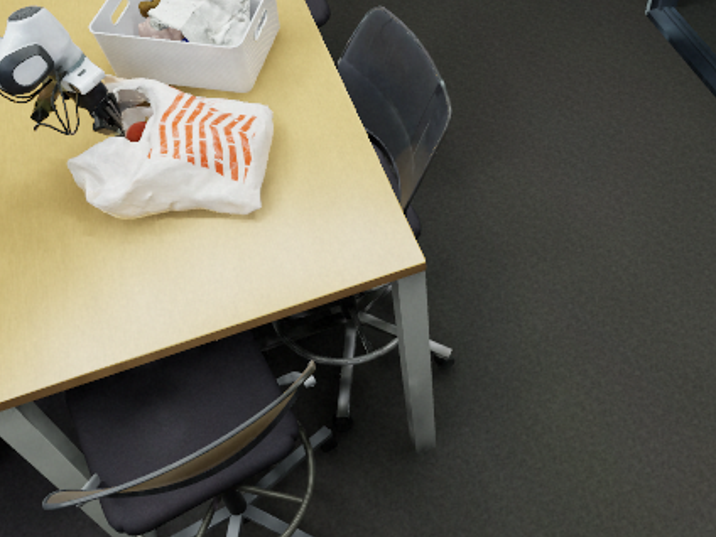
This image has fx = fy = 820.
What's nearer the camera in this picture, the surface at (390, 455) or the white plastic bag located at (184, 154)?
white plastic bag located at (184, 154)
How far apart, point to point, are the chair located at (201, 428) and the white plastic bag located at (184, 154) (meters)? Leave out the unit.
0.59
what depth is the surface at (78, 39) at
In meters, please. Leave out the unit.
2.22
